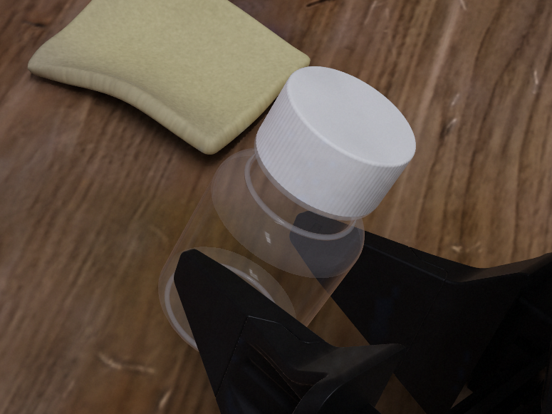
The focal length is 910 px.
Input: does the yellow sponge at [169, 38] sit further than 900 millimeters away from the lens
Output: No
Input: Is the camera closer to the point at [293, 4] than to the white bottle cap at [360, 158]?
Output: No
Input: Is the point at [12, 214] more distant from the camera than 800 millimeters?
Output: No
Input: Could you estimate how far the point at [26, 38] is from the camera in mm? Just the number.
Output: 434
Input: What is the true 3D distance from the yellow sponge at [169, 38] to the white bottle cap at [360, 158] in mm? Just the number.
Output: 227
